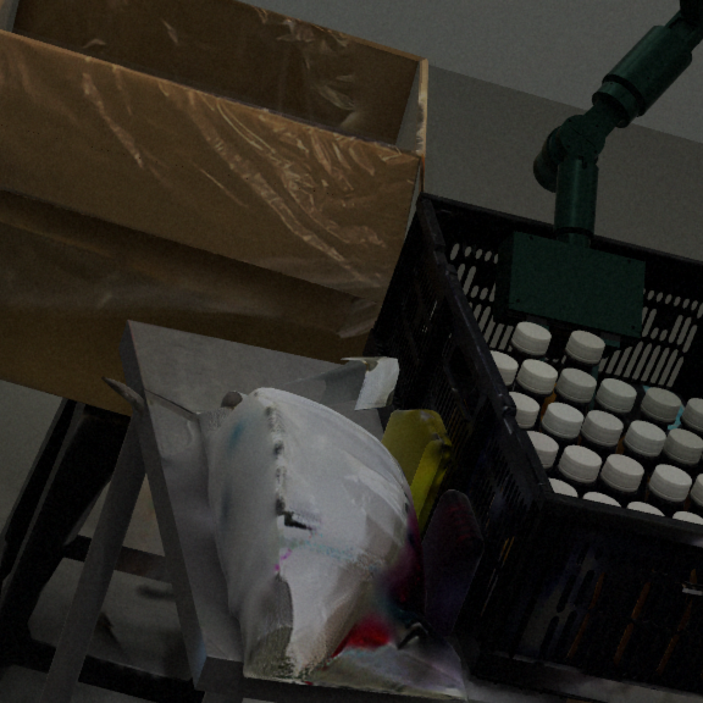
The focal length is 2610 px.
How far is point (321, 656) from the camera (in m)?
2.233
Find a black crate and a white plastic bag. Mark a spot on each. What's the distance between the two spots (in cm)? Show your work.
Black crate: at (427, 366), depth ≈ 263.1 cm
White plastic bag: at (286, 492), depth ≈ 227.1 cm
Difference in the image plane ≈ 15.9 cm
Depth difference = 263.1 - 227.1 = 36.0 cm
Distance = √(difference in the image plane² + depth difference²) = √(15.9² + 36.0²) = 39.4 cm
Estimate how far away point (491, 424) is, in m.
2.433
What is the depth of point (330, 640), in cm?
224.1
